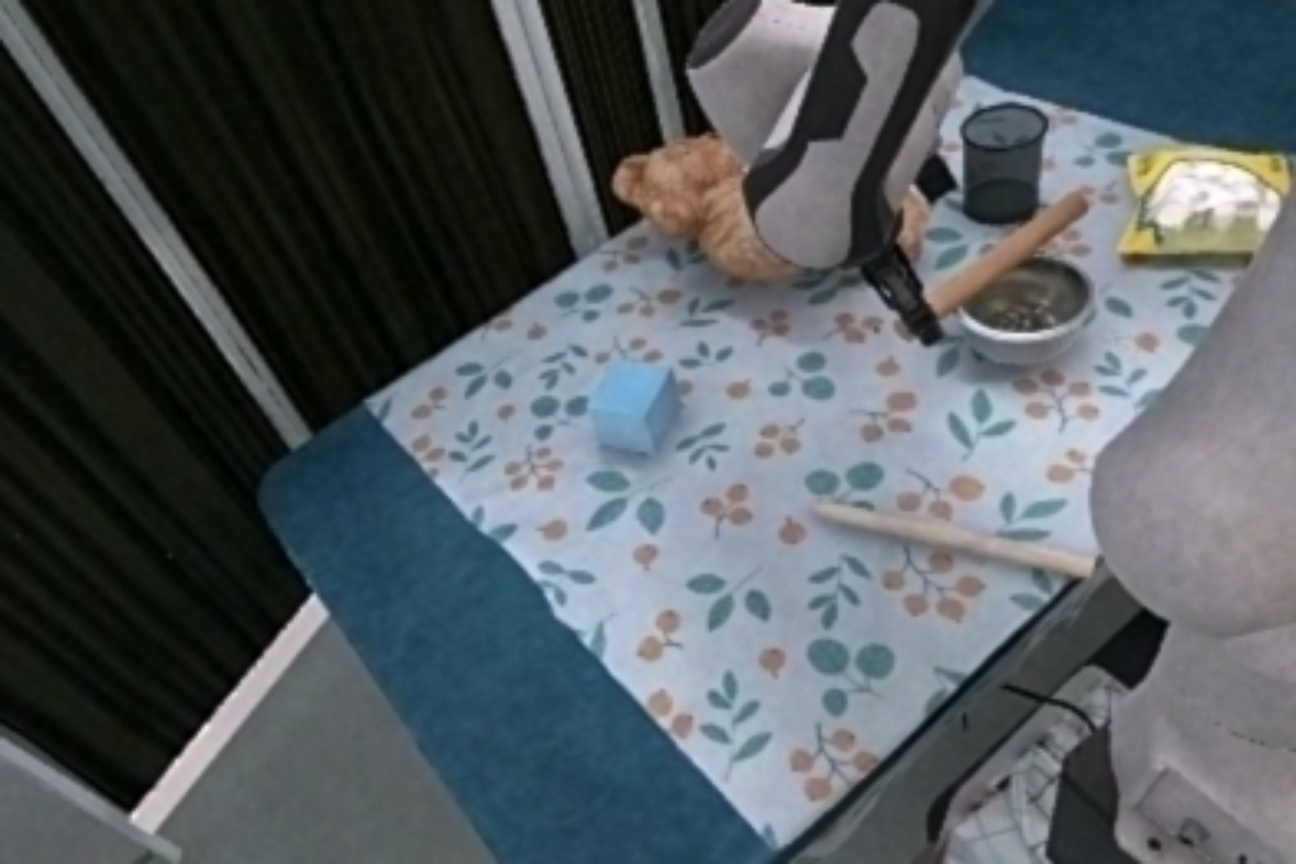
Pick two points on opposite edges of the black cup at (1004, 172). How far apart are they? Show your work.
Actual size ≈ 13.5 cm
Opposite edges: (1004, 102), (1004, 224)
Apparent size = 224 - 102 = 122 px
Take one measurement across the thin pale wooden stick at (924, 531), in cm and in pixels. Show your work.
Actual size ≈ 23.2 cm
Opposite edges: (815, 507), (1094, 569)
Apparent size = √((1094 - 815)² + (569 - 507)²) = 286 px
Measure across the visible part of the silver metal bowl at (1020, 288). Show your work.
Actual size ≈ 12.8 cm
Opposite edges: (979, 352), (1088, 272)
Apparent size = √((1088 - 979)² + (352 - 272)²) = 135 px
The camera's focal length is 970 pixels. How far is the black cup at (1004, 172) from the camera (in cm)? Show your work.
Distance from the camera = focal length · actual size / apparent size = 970 · 13.5 / 122 = 107.3 cm
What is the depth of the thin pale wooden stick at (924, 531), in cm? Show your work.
Distance from the camera = focal length · actual size / apparent size = 970 · 23.2 / 286 = 78.7 cm
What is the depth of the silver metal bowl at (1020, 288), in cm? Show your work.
Distance from the camera = focal length · actual size / apparent size = 970 · 12.8 / 135 = 92.0 cm
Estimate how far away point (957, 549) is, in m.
0.82
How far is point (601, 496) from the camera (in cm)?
96.8
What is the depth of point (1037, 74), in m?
1.29
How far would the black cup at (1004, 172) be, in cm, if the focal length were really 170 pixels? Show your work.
Distance from the camera = focal length · actual size / apparent size = 170 · 13.5 / 122 = 18.8 cm
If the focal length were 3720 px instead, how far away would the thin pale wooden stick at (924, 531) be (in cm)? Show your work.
Distance from the camera = focal length · actual size / apparent size = 3720 · 23.2 / 286 = 301.8 cm
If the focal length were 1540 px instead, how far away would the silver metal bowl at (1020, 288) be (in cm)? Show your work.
Distance from the camera = focal length · actual size / apparent size = 1540 · 12.8 / 135 = 146.0 cm
